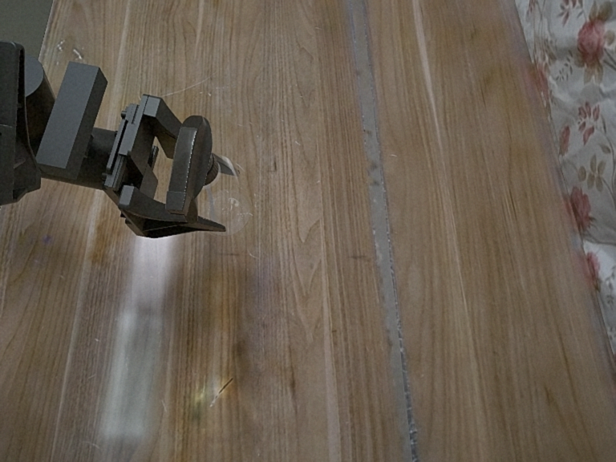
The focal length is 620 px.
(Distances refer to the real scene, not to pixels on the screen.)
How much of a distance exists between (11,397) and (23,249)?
0.17 metres

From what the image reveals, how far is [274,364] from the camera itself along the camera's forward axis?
0.69 meters

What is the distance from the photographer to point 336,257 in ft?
2.52

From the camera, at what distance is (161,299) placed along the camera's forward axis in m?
0.71

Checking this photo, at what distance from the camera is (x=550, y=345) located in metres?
0.74

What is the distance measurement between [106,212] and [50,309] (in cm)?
13.4

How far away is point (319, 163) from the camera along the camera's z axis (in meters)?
0.83

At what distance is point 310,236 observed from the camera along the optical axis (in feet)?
2.55

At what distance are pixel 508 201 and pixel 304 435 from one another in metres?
0.42

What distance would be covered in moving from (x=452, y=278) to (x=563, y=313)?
0.14 meters

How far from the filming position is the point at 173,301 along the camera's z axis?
71.4 cm

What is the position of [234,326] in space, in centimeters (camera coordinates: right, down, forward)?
(-8.4, 10.9, 70.8)

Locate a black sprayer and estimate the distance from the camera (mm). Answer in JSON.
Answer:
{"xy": [189, 160], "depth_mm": 491}

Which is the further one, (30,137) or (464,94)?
(464,94)

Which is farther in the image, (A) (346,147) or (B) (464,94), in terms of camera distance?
(B) (464,94)

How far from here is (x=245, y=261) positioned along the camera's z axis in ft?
2.46

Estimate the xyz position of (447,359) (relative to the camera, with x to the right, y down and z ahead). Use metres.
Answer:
(0.162, 0.150, 0.720)

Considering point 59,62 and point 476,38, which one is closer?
point 59,62
